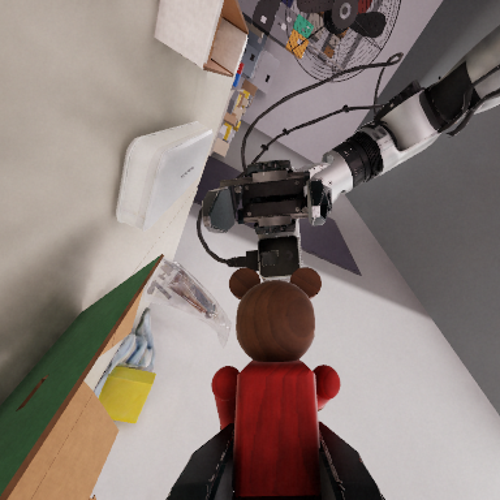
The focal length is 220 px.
[request] Side of the white box at (158, 182) with respect to the end effector: left or right?
[reply] left
[request] my fingertips and the cardboard packaging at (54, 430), less than 76 cm apart?
[reply] yes
